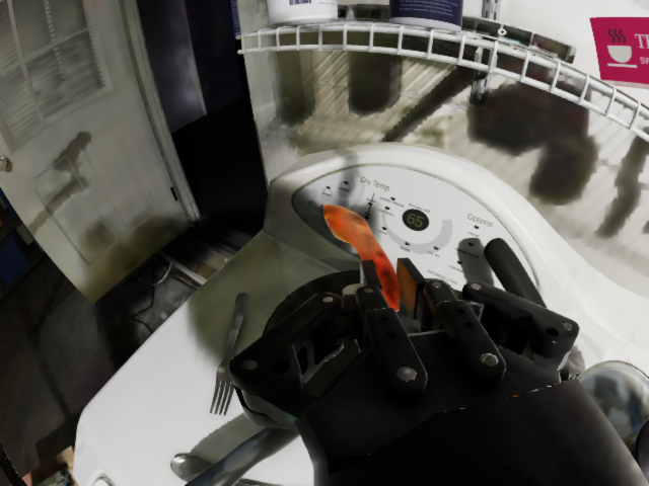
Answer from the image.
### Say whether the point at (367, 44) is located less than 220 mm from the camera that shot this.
No

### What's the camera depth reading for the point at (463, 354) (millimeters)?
73

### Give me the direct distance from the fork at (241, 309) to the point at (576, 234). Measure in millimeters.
687

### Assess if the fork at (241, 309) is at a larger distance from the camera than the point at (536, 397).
Yes

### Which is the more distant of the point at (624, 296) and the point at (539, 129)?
point at (539, 129)

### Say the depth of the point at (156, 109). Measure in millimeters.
1099

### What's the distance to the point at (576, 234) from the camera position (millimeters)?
454

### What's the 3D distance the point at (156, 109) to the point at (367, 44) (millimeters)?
1133

